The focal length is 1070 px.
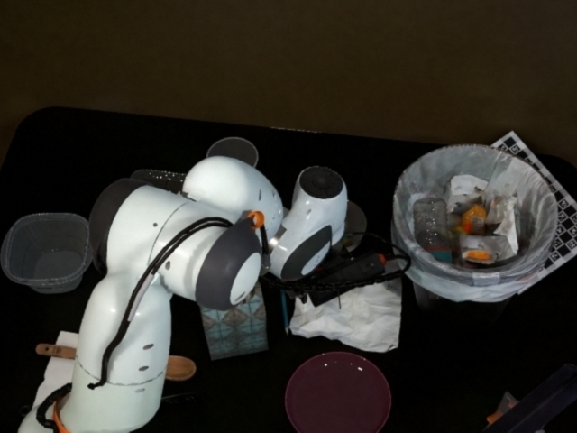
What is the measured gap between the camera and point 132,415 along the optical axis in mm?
1278

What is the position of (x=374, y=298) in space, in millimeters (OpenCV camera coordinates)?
(163, 155, 2022)

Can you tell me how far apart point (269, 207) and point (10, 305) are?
860mm

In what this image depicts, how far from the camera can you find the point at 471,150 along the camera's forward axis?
6.149 ft

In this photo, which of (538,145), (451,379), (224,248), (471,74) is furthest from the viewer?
(538,145)

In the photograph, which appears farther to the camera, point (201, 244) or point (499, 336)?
point (499, 336)

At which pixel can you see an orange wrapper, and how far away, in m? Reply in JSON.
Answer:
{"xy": [468, 223], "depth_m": 1.858}

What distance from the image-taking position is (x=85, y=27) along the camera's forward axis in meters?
2.134

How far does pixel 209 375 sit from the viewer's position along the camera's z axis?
1945 mm

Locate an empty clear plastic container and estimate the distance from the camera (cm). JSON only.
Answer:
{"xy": [61, 254], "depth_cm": 210.8}

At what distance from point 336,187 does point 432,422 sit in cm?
50.6

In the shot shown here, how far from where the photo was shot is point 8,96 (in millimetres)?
2356

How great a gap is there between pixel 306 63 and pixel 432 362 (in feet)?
2.083

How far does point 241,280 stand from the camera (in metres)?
1.237

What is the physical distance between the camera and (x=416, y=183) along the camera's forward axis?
1856 millimetres

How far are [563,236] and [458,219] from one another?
0.759ft

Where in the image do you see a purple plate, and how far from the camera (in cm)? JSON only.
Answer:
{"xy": [349, 407], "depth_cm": 189.1}

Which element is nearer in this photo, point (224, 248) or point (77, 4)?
point (224, 248)

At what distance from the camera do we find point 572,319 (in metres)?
1.983

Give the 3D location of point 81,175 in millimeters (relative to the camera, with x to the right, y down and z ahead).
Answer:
(-429, -85, 2226)
